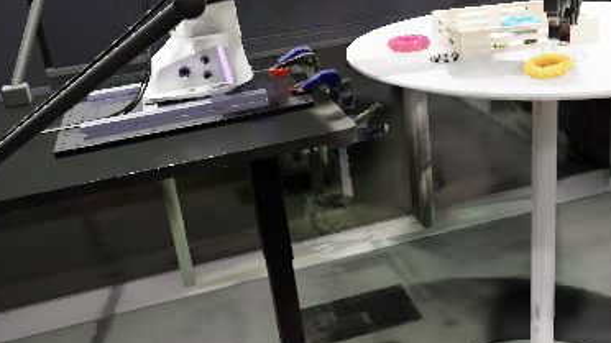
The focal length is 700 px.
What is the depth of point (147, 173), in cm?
110.7
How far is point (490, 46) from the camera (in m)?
1.48
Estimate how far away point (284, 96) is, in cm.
136.4
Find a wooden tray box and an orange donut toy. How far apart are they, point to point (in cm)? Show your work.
Wooden tray box: at (482, 38), depth: about 146.9 cm
Orange donut toy: at (555, 61), depth: about 129.4 cm
Gap in the image plane: about 12.8 cm
Depth gap = 146.9 - 129.4 = 17.5 cm
Total distance = sqrt(gap in the image plane^2 + depth gap^2) = sqrt(12.8^2 + 17.5^2) = 21.7 cm
